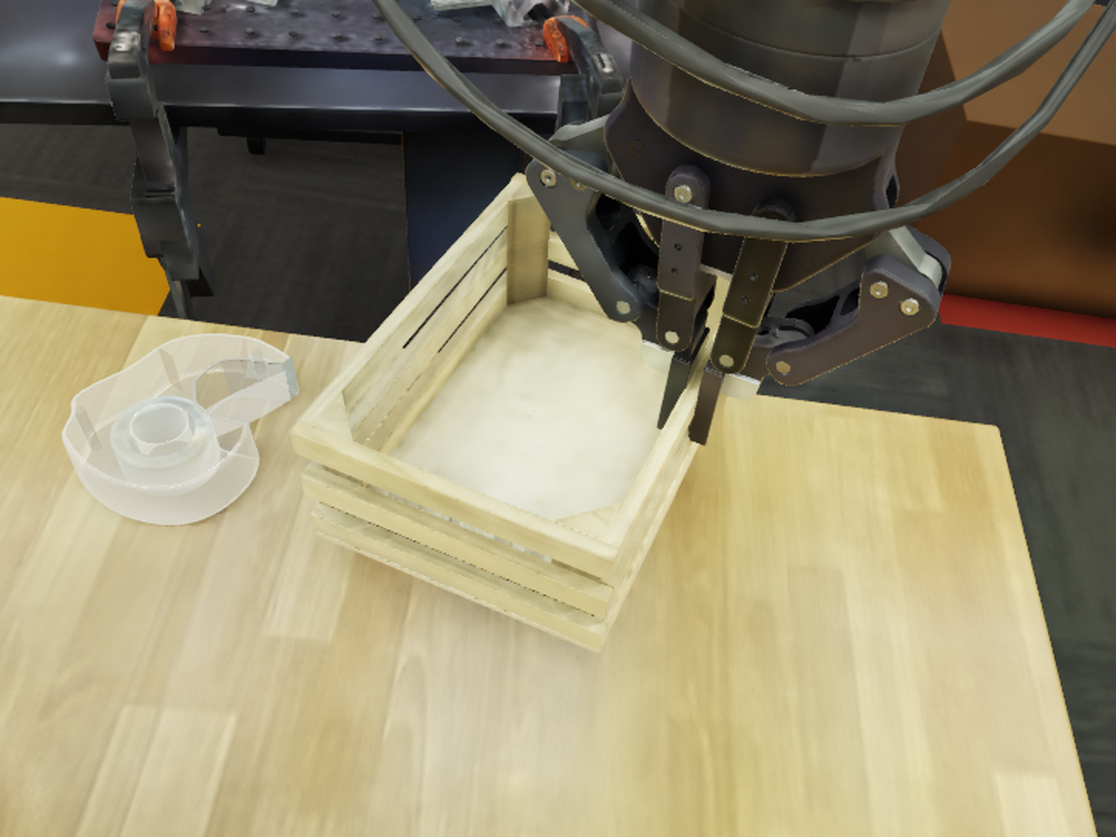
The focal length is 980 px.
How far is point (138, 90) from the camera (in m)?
0.52
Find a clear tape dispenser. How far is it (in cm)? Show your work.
Location: (202, 423)
Opposite edges: (86, 488), (294, 367)
Size in pixels = sqrt((294 - 86)^2 + (488 - 367)^2) = 241 px
Real size ≈ 9.8 cm
Depth = focal length * real size / size in pixels = 980 * 9.8 / 241 = 39.9 cm
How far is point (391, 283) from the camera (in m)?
1.52
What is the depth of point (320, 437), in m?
0.30
